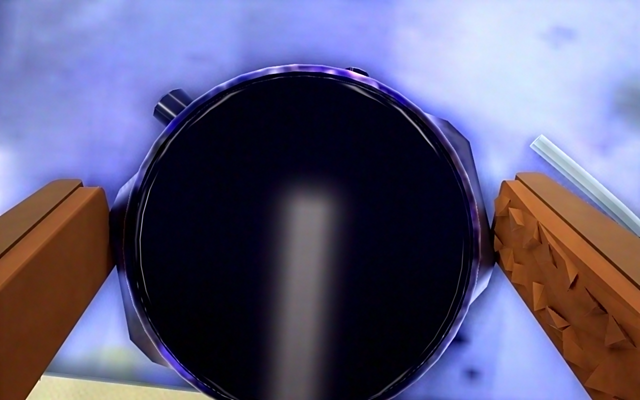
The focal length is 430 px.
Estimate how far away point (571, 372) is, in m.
0.071
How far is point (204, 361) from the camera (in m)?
0.055
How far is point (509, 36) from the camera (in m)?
0.075
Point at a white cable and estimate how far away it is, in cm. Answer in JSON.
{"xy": [598, 194], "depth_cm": 6.8}
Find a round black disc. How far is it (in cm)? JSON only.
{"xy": [340, 197], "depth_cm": 5.7}
